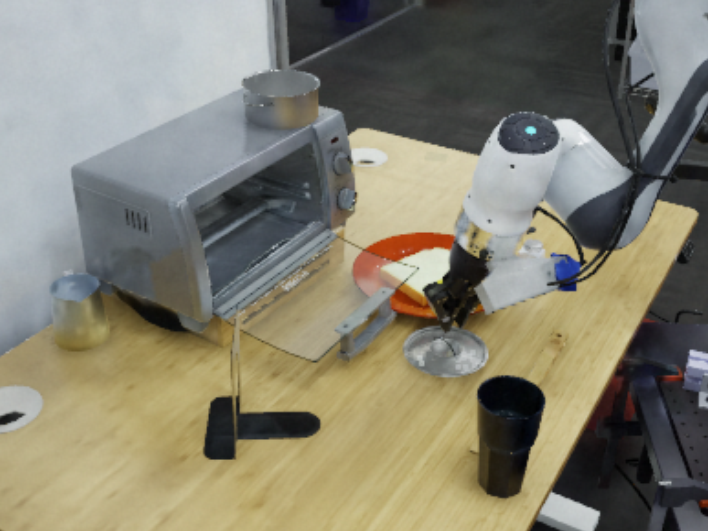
> Which is further off, the silver pot lid seen at [432, 356] or the black cup seen at [509, 411]? Answer in a sentence.
Between the silver pot lid seen at [432, 356] and the black cup seen at [509, 411], the one lying at greater depth is the silver pot lid.
> How far is the small steel pitcher seen at [85, 326] from me, looking through this camera in meters? Answer in a sentence.
The distance from the camera to the small steel pitcher seen at [85, 326] comes out to 1.28 m.
> How far is pixel [701, 376] from where the picture was taken in meters? Answer in a sentence.
The estimated depth of pixel [701, 376] from the camera is 1.34 m.
> So how far is the silver pot lid seen at [432, 356] from the grey toaster oven seen at [156, 231] in meters? Answer in a sentence.
The direct distance between the silver pot lid seen at [432, 356] and the grey toaster oven seen at [156, 231] works out to 0.42 m.
